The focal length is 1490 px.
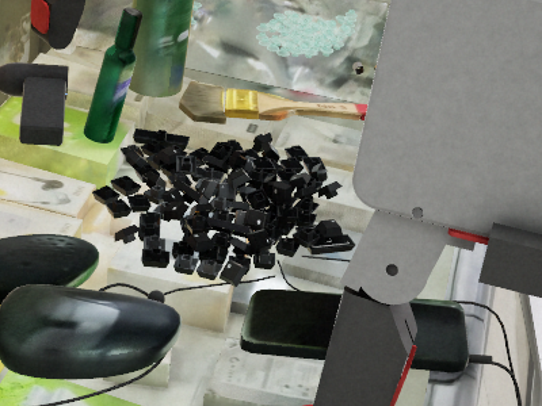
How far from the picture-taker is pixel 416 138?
2.227 feet

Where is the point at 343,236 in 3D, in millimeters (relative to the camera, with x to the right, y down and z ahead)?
(62, 28, 1266)

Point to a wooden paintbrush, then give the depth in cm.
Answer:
(274, 107), 145.9 cm

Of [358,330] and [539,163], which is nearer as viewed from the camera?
[539,163]

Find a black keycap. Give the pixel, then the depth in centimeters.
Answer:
(198, 241), 120.7 centimeters

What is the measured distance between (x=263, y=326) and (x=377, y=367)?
419mm

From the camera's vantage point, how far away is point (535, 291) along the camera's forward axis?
0.662 m

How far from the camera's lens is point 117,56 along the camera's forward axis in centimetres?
132.9

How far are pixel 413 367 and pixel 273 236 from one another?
19.9cm

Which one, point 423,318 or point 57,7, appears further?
point 57,7

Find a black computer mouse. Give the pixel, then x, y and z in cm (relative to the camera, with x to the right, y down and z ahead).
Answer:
(48, 316), at (-16.1, 8.2, 107.6)

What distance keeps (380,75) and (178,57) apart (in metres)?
0.793

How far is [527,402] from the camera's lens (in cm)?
143.3

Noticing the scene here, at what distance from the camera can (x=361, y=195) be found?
69.2cm

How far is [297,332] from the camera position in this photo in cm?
112.8

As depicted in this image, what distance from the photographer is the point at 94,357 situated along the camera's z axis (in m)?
1.056

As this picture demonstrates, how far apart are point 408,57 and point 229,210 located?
2.053 feet

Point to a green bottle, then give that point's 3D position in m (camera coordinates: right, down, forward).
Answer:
[123,61], at (-0.131, -0.127, 1.330)

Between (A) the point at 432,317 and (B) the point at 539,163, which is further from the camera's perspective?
(A) the point at 432,317

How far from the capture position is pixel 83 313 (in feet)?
3.551

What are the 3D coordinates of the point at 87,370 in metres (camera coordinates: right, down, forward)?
(-0.130, 0.119, 1.058)
